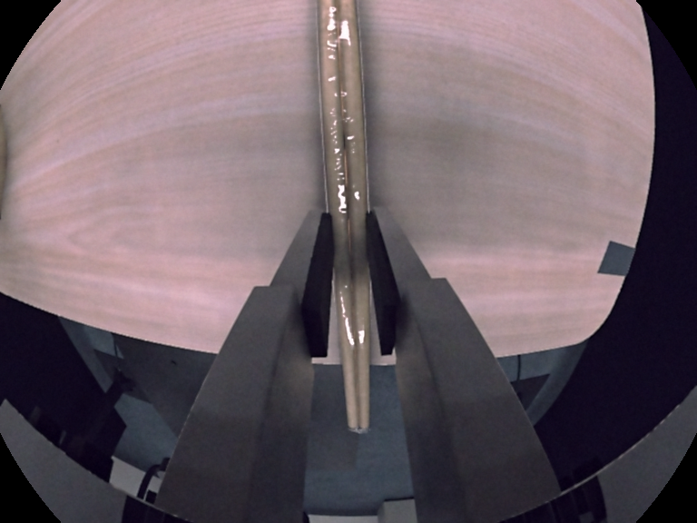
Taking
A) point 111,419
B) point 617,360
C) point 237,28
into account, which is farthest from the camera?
point 111,419

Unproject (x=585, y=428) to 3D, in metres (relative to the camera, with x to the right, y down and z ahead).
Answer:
(0.950, 0.667, 0.615)

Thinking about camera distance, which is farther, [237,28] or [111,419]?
[111,419]

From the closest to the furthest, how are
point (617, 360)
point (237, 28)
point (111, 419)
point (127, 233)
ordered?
point (237, 28), point (127, 233), point (617, 360), point (111, 419)

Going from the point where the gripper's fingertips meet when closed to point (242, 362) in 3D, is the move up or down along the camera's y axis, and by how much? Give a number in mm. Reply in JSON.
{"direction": "down", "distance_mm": 21}

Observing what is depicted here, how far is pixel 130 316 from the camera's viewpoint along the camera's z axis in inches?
4.50

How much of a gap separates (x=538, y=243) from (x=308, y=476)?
193.1 centimetres

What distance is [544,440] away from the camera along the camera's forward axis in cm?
83.3

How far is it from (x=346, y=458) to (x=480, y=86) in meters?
0.69

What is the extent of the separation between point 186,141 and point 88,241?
0.09 meters

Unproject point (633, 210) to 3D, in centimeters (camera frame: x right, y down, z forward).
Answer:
(16.3, -2.9, 8.8)

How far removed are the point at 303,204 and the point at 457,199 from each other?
5.6cm

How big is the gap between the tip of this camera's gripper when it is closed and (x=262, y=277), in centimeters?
4.4

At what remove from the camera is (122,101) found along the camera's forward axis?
7.0cm

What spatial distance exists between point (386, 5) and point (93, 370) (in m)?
2.04

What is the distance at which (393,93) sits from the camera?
0.248 feet

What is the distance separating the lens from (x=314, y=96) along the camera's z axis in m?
0.08

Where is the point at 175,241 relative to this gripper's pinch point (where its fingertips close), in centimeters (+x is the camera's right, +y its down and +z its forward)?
(-7.3, 0.1, 1.4)

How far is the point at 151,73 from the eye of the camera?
0.220 feet

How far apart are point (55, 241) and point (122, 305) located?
0.07 m

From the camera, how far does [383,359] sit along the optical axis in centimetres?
12.1

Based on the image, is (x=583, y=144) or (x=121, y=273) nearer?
(x=583, y=144)

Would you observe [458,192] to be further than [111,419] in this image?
No

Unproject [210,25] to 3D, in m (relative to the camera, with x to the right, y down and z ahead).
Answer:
(-0.051, -0.087, 0.062)

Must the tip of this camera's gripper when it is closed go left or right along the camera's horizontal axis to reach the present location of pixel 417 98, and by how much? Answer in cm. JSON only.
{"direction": "right", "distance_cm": 2.3}

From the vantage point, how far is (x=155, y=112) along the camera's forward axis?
74 mm

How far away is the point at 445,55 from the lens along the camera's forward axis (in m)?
0.07
